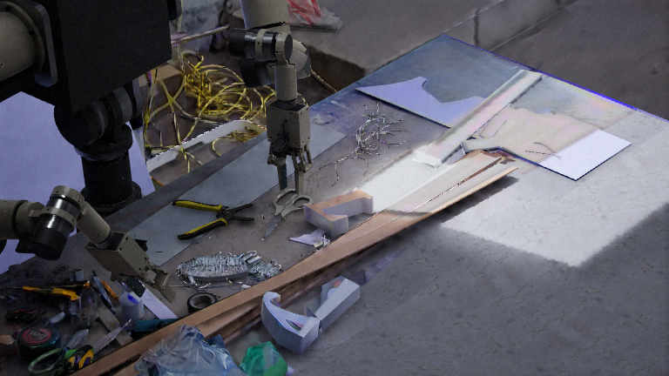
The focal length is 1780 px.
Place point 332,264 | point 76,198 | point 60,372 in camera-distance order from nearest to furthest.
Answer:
point 76,198 → point 60,372 → point 332,264

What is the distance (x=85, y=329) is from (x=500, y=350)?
78.2 centimetres

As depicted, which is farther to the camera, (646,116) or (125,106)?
(646,116)

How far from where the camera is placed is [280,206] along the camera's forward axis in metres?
3.70

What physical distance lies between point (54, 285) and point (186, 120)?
2144 millimetres

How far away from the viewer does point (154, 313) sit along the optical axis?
3411 mm

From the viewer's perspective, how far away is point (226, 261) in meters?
3.52

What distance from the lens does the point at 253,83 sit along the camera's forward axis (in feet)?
12.52

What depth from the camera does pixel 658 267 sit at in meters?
3.48

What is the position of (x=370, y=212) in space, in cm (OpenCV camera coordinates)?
(7.5, 5.1, 367.0)

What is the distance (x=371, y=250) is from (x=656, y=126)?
0.78 m

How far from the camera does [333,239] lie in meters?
3.60

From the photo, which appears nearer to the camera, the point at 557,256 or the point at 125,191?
the point at 557,256

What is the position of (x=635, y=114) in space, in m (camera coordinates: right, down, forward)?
(0.672, -0.164, 3.974)

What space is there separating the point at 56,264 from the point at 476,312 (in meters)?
0.85

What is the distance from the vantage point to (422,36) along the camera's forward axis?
5.60 metres

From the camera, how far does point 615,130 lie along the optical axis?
392.0 centimetres
